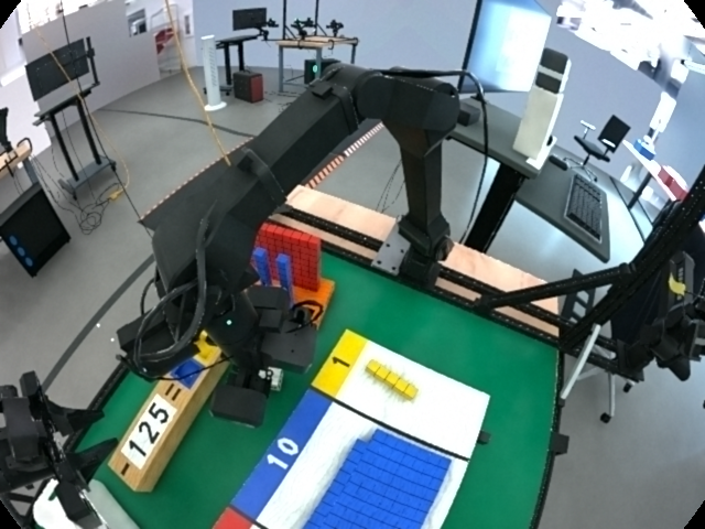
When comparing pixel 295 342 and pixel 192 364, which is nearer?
pixel 295 342

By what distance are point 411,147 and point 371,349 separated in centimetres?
25.6

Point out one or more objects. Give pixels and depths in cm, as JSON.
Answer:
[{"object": "long wooden block", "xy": [197, 384], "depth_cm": 35.2}, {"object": "number bar", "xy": [151, 423], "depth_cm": 29.9}]

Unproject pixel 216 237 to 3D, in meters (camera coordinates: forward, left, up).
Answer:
(0.176, 0.089, 0.018)

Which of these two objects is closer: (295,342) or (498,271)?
(295,342)

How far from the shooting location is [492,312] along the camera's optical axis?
20.76 inches

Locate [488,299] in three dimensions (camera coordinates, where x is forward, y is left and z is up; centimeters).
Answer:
(51.1, -25.8, -6.6)

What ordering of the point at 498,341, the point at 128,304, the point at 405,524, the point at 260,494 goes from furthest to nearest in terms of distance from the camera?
the point at 128,304 > the point at 498,341 > the point at 260,494 > the point at 405,524

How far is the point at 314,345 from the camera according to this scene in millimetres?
308

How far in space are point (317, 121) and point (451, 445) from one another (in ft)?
1.197

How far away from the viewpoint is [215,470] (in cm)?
31.2

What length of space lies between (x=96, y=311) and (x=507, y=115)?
7.894 ft

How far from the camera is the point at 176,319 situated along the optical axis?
0.653 ft

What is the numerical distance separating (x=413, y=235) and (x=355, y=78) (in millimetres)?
293

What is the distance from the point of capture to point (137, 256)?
5.118 feet

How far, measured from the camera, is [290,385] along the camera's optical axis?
0.417 m

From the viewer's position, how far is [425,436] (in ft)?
0.987

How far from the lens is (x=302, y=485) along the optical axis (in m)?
0.253
